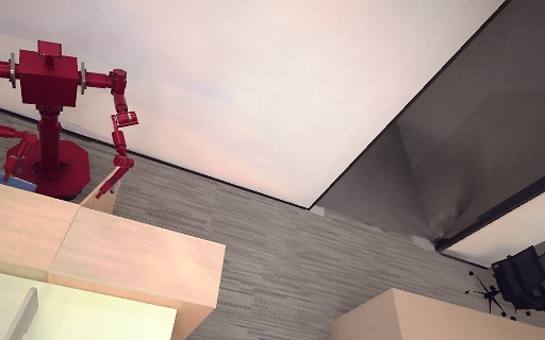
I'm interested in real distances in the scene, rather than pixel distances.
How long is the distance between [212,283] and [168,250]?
0.33 m

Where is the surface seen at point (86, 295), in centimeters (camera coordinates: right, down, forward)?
(-101.8, 69.1, 191.3)

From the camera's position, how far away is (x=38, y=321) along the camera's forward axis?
5.752 feet

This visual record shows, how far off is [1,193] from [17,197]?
0.247ft

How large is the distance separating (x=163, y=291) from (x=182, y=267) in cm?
18.1

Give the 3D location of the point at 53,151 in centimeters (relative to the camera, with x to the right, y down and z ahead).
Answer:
(-162.2, -13.8, 259.0)

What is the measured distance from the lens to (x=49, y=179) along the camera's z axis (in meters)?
2.72

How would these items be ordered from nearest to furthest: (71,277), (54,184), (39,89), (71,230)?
(71,277)
(71,230)
(39,89)
(54,184)

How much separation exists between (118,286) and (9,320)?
19.79 inches

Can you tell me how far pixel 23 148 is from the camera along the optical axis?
2049mm

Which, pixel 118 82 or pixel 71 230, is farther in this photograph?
pixel 118 82

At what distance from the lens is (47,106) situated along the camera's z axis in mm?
2269

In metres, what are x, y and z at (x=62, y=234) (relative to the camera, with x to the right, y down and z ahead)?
(-1.149, 0.352, 1.909)

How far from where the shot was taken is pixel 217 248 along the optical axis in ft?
7.44

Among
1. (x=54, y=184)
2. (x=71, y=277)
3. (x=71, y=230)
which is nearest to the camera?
(x=71, y=277)

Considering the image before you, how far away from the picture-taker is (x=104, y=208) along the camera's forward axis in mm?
2550

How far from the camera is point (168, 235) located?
7.126 feet

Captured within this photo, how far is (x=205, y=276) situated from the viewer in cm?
211.8

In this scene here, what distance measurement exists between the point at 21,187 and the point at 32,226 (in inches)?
13.60

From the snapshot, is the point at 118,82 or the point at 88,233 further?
the point at 118,82

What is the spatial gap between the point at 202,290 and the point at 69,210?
892mm

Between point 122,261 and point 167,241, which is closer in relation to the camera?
point 122,261

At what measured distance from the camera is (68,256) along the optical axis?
1.85 meters
